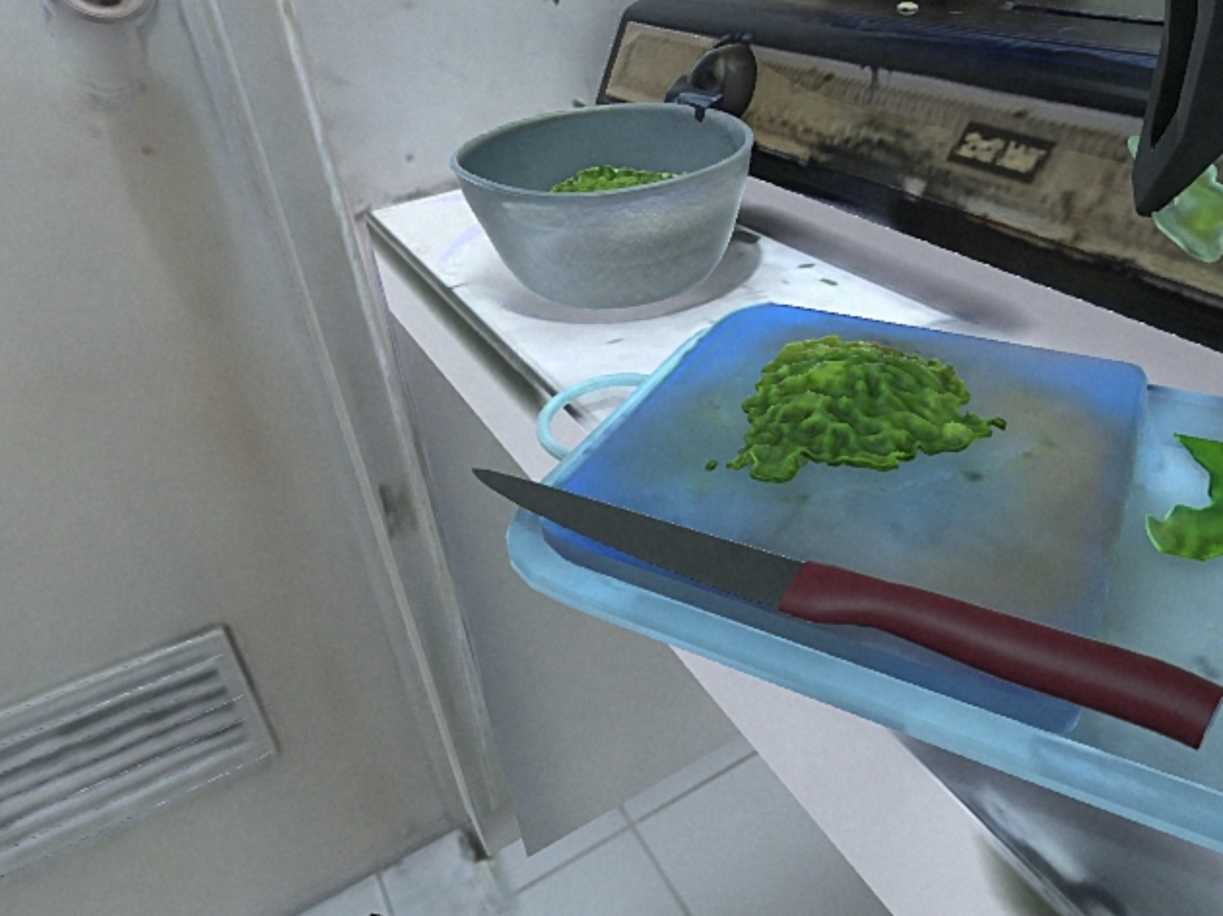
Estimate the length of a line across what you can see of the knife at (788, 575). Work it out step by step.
Actual size: about 21.6 cm
Opposite edges: (474, 472), (1215, 716)
Size in pixels = sqrt((1215 - 474)^2 + (716 - 472)^2) = 780 px
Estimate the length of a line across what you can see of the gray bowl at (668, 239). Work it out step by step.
Actual size: about 13.7 cm
Opposite edges: (469, 206), (739, 206)
Size in pixels = 739 - 469 = 270 px
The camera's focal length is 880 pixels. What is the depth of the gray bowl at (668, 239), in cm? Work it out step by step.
Distance from the camera = focal length * actual size / size in pixels = 880 * 13.7 / 270 = 44.7 cm
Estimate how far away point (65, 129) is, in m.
0.59
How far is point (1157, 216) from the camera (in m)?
0.20
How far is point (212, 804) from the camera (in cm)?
90.3
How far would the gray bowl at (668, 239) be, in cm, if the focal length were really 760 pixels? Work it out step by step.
Distance from the camera = focal length * actual size / size in pixels = 760 * 13.7 / 270 = 38.6 cm
